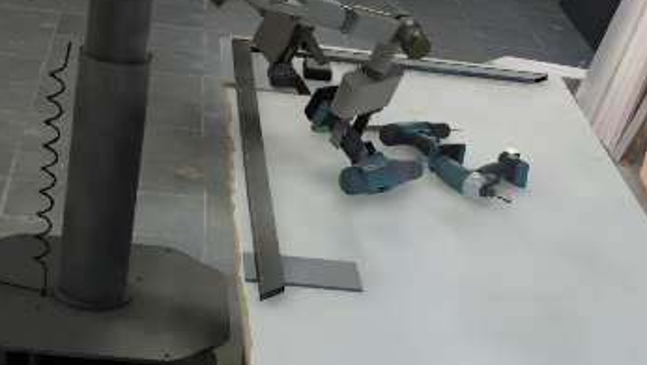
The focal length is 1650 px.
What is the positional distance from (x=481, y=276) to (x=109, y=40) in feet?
3.207

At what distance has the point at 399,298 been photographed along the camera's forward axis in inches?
112.77

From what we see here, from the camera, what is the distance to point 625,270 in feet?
10.234

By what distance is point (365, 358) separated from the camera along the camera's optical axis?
2641mm

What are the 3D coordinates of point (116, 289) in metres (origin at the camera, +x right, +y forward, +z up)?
(-0.461, 3.680, -0.238)

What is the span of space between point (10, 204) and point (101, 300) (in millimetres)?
1464

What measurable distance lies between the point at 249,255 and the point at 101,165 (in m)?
0.724

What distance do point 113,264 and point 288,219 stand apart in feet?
2.209

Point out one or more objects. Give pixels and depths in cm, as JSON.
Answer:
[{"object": "teal impact driver", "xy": [464, 182], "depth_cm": 332.8}, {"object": "small grey offcut", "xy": [313, 272], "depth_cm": 289.6}, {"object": "teal cordless drill", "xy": [417, 137], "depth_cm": 352.1}]

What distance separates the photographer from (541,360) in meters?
2.724

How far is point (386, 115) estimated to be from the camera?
3.747 metres

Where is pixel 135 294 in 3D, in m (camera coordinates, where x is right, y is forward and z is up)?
(-0.429, 3.760, -0.256)

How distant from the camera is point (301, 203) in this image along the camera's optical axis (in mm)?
3198

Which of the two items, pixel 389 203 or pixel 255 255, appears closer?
pixel 255 255

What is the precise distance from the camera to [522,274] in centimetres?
303.5

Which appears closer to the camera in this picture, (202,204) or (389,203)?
(389,203)

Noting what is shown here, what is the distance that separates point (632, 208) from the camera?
342.4 centimetres
